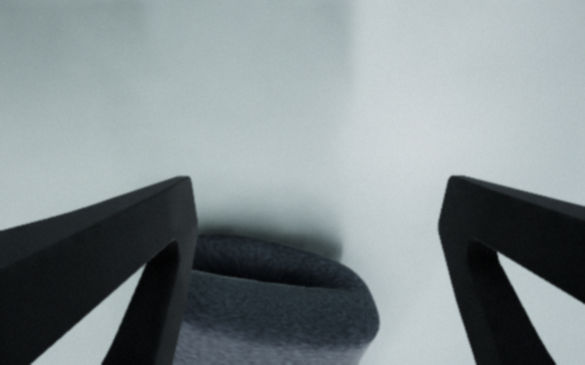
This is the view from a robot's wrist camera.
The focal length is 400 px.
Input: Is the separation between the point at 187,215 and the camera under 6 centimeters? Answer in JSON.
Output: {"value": false}
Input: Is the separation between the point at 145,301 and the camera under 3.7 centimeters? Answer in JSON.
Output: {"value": false}
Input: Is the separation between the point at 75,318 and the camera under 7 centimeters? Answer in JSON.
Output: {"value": true}
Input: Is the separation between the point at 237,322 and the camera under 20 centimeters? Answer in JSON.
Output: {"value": true}
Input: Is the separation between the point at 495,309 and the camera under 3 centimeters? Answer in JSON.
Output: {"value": false}
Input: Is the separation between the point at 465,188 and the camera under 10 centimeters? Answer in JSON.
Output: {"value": true}
